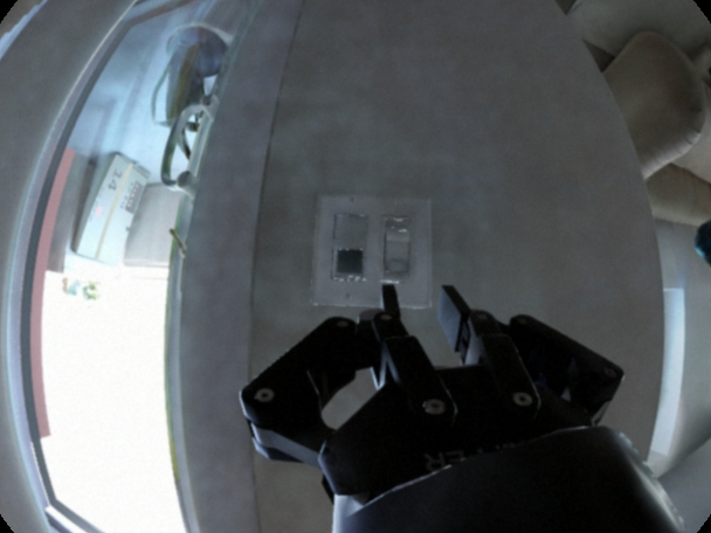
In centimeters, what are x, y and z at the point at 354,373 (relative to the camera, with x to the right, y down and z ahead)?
(0.0, 4.6, 12.2)

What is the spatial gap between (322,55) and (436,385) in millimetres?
428

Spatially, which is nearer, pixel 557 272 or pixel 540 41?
pixel 557 272

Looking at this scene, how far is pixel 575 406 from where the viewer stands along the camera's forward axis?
2.68 inches

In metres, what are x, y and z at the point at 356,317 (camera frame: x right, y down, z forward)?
(0.001, 0.049, 0.282)

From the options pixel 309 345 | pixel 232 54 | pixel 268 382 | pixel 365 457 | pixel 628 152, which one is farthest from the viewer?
pixel 232 54

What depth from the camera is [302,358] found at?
0.10 meters

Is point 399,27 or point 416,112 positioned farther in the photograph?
point 399,27

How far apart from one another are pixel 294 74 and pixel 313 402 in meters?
0.40

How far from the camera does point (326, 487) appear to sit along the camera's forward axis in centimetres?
6.6

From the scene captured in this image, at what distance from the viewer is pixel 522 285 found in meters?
0.28

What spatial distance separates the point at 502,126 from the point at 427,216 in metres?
0.17

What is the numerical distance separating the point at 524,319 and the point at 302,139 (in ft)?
0.97

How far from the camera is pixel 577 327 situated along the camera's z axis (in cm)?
27.5

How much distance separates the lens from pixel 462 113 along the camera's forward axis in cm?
32.2

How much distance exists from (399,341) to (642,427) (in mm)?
483

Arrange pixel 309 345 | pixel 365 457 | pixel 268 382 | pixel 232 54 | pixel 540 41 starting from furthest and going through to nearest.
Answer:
pixel 232 54 > pixel 540 41 > pixel 309 345 > pixel 268 382 > pixel 365 457

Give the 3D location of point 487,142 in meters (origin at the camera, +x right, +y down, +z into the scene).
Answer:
(0.159, -0.151, 0.315)

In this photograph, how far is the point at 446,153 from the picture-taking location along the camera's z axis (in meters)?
0.31

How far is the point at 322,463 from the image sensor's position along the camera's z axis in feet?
0.21

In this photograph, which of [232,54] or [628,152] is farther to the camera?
[232,54]

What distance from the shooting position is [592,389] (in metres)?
0.07

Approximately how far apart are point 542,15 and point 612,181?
1.348ft
